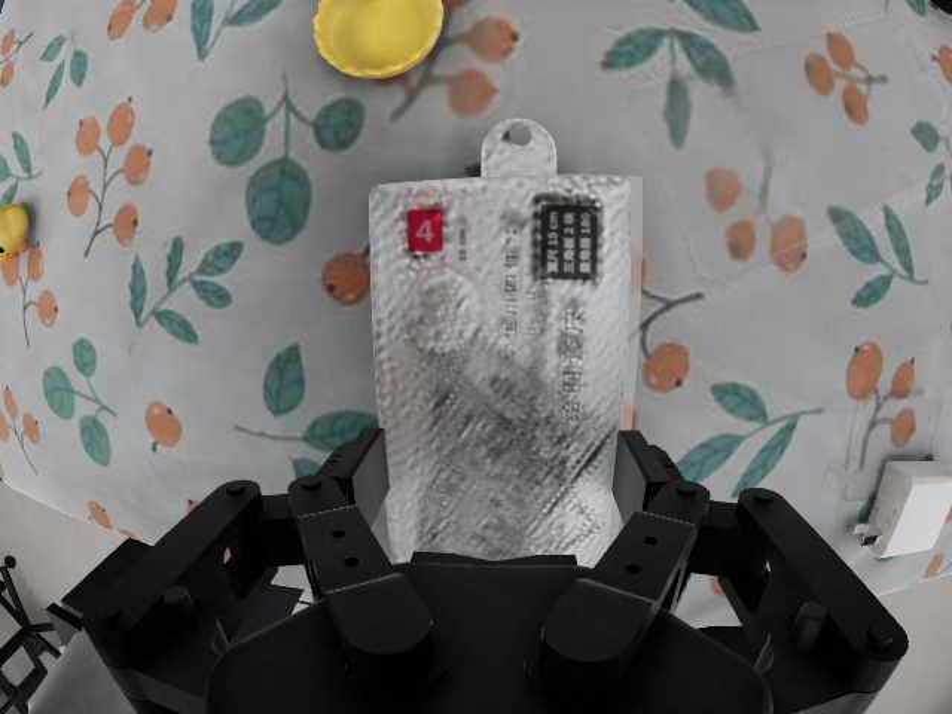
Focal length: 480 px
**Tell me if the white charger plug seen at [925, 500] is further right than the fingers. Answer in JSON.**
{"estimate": true}

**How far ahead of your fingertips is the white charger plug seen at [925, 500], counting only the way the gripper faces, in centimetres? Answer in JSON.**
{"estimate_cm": 1.7}

